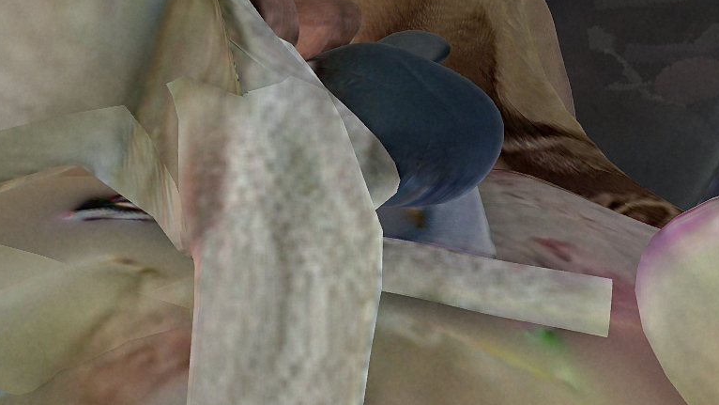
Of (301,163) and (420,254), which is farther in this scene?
(420,254)

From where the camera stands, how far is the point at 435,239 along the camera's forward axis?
136mm

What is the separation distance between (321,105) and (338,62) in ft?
0.207

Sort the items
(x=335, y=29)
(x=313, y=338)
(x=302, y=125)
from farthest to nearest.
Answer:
(x=335, y=29)
(x=302, y=125)
(x=313, y=338)

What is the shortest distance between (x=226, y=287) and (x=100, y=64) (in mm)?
64

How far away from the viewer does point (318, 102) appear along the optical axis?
0.220 feet

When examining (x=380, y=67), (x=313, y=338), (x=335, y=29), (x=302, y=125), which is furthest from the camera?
(x=335, y=29)

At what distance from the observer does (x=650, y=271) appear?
72mm

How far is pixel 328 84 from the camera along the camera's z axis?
115mm

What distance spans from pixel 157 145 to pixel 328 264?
65mm

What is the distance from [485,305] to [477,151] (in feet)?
0.183

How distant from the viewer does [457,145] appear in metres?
0.104

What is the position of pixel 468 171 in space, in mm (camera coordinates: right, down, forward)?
(40, -11, 111)

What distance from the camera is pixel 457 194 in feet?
0.396

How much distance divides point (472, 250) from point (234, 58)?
0.378 feet

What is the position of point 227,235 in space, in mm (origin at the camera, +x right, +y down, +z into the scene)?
(-22, 6, 47)

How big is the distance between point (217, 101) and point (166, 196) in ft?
0.131

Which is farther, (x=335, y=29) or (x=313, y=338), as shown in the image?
(x=335, y=29)

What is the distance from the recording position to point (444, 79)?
11.3 centimetres

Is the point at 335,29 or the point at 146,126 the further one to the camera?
the point at 335,29

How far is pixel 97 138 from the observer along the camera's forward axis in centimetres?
7.9

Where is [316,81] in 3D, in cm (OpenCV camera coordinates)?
(-1.1, -2.9, 7.2)

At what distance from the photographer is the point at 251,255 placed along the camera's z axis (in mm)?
44
